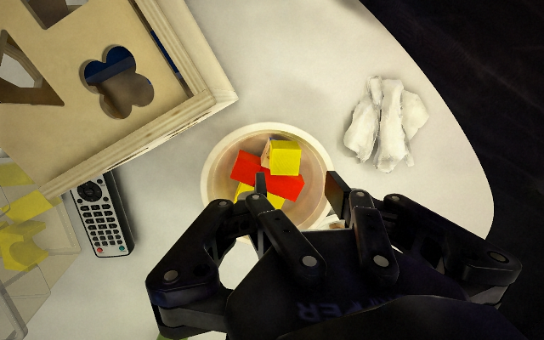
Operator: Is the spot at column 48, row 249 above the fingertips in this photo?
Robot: no
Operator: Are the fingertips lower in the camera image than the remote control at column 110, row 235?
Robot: no
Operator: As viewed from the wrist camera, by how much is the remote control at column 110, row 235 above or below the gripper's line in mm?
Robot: 124 mm down
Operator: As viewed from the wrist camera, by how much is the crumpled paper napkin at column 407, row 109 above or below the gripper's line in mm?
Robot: 39 mm up
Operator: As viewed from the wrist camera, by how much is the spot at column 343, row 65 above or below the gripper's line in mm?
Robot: 90 mm up
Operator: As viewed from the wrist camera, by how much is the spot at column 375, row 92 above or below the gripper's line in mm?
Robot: 60 mm up
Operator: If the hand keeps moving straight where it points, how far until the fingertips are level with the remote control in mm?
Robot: approximately 98 mm
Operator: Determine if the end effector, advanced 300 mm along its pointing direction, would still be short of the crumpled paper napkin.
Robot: no
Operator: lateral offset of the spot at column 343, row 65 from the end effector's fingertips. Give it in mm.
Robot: 80 mm to the right
